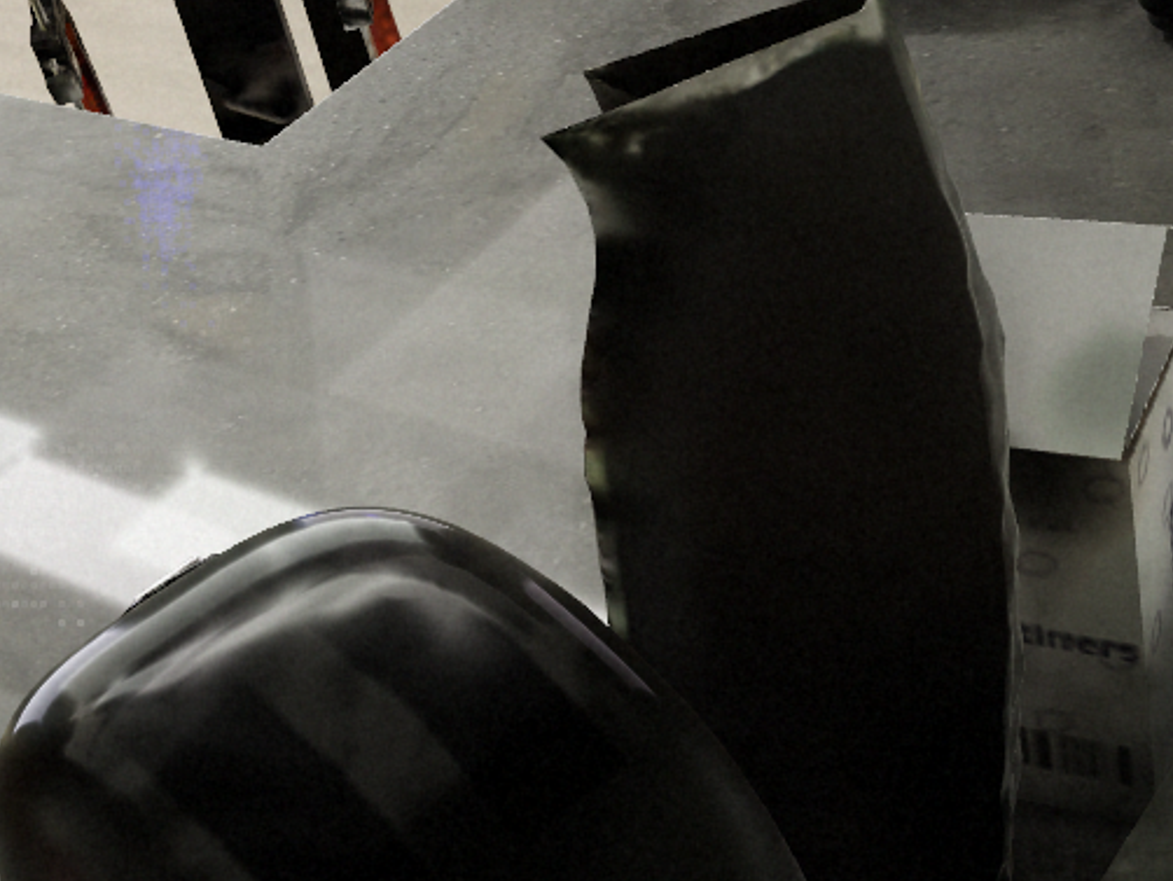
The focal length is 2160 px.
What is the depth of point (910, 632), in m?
0.559
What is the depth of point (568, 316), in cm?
93.2
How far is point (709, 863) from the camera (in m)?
0.452
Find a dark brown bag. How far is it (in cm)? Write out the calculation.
Location: (783, 529)
Opposite edges: (593, 515), (1009, 460)
Size in the image = √((1009 − 593)² + (515 − 460)²) = 420 px
Actual size ≈ 10.9 cm
Depth = focal length × actual size / size in the image = 2160 × 10.9 / 420 = 56.1 cm
